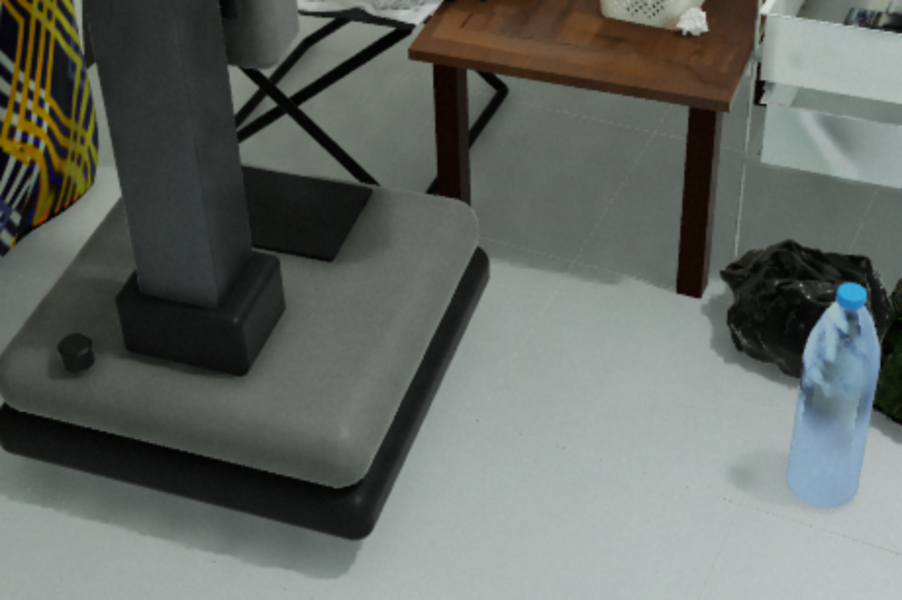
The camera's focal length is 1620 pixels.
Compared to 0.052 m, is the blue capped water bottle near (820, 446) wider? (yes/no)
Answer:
Yes.
